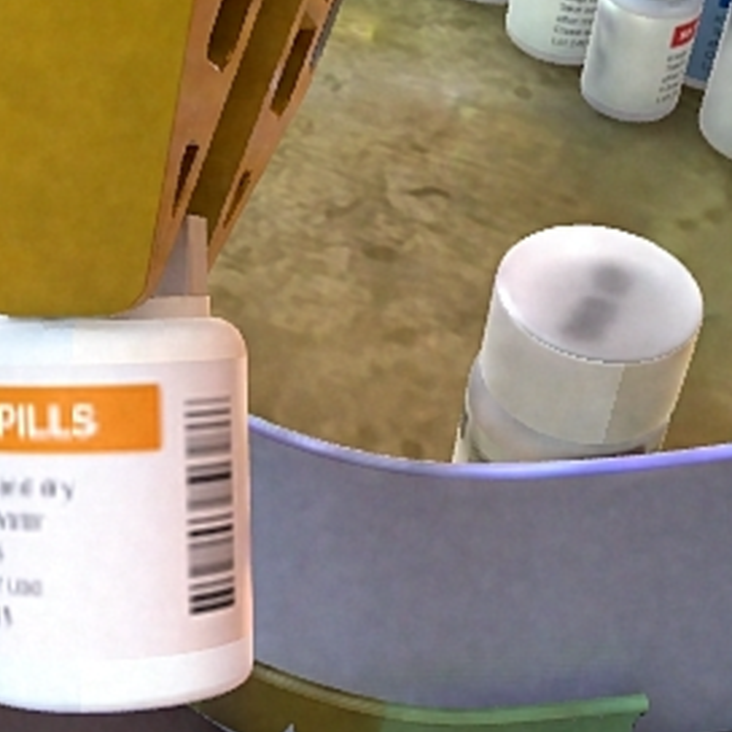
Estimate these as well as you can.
Question: Which would the camera see as farther away: the white bottle seen at x=130, y=596 or the point at x=456, y=652?
Answer: point at x=456, y=652

Question: Which has the lower depth value, the point at x=302, y=335 or the point at x=297, y=601?
Answer: point at x=297, y=601

Question: In this photo, does the point at x=257, y=79 lie less than 8.1 cm from the point the shot was taken from?
Answer: No

Question: farther from camera: the point at x=71, y=641 than the point at x=313, y=232?
Answer: No

Question: Q: distance between the point at x=297, y=601 and the white bottle seen at x=130, y=596, in cm? No need to be exact. Number only.
Answer: 12

Question: I'm wondering how far the point at x=456, y=652 is from the point at x=313, y=232. Use cm. No need to be exact. Number only.
Answer: 14

Question: Tell me how far into the scene the point at x=512, y=730 sits, measured from the camera. Use cm. No need to be exact. Number only.
Answer: 28

